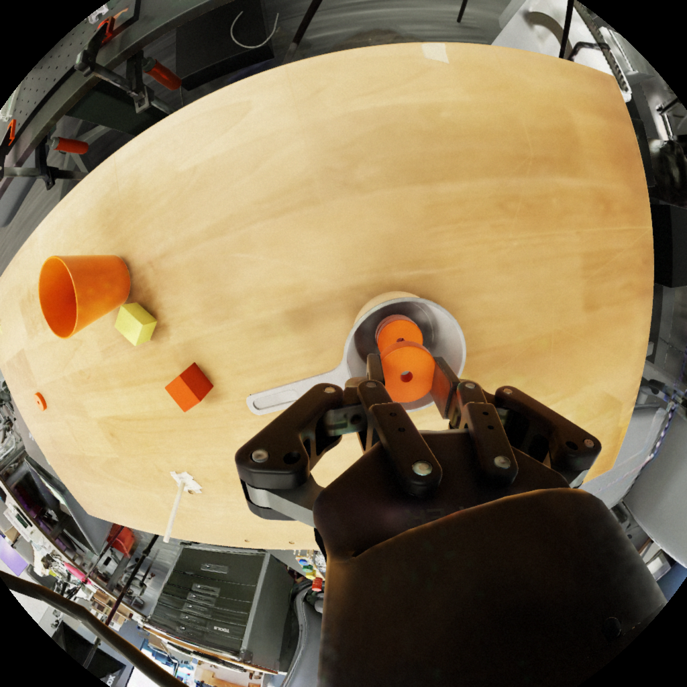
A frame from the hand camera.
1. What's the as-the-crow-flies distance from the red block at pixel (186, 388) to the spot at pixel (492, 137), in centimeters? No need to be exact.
36 centimeters or so.
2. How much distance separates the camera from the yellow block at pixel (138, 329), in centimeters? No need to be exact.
Maybe 23 centimeters.
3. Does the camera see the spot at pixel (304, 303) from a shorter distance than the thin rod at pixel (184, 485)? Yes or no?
Yes
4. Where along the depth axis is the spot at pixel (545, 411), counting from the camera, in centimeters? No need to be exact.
Around 10 centimeters.
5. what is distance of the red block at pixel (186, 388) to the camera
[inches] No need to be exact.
I'd say 9 inches.
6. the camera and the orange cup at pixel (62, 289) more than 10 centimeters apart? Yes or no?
Yes
